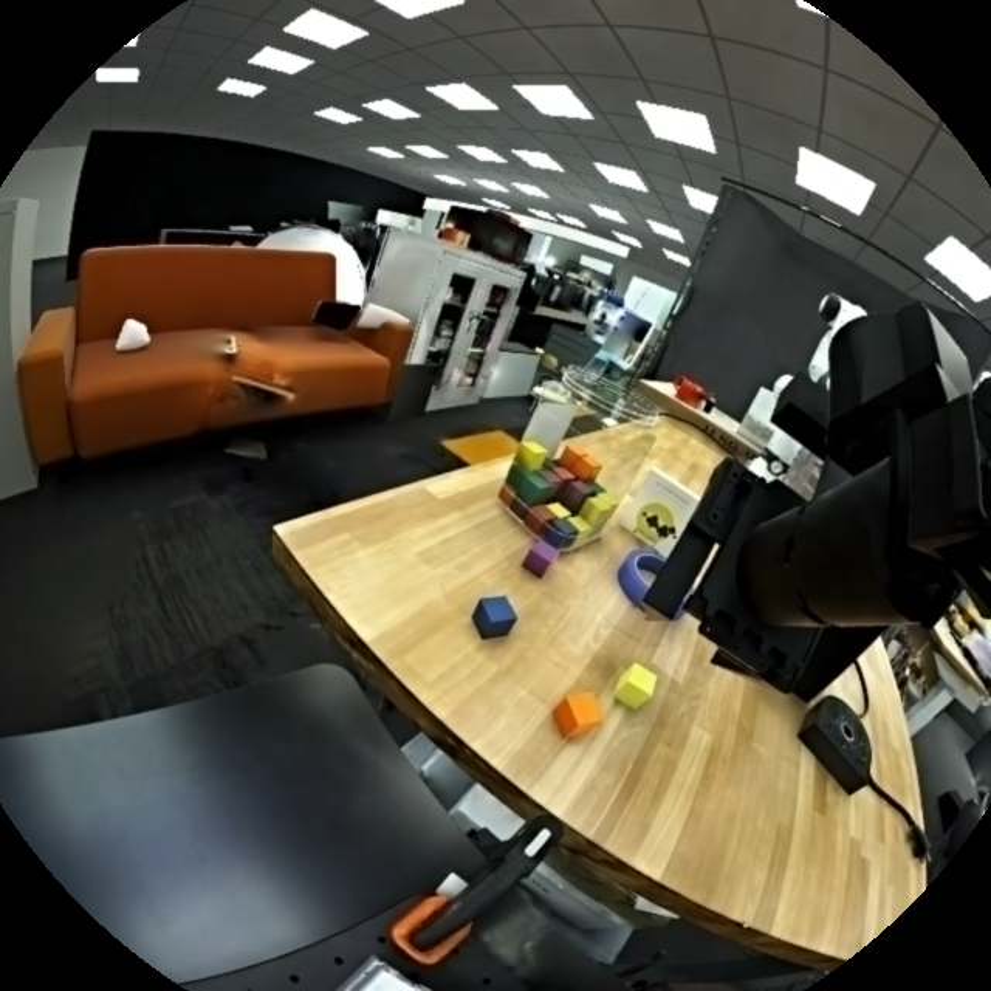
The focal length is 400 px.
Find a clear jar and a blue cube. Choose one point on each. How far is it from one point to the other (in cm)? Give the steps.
Clear jar: pixel (578, 459), depth ~ 41.2 cm
Blue cube: pixel (491, 617), depth ~ 31.0 cm
Offset across the image ~ 16.2 cm
Depth offset = 41.2 - 31.0 = 10.2 cm
Distance = sqrt(offset across the image**2 + depth offset**2) = sqrt(16.2**2 + 10.2**2) = 19.1 cm
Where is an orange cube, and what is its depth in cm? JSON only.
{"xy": [576, 722], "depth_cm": 24.9}
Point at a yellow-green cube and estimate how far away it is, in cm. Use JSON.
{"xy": [644, 683], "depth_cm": 29.8}
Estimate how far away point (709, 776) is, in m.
0.254
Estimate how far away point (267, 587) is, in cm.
107.7
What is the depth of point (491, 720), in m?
0.257
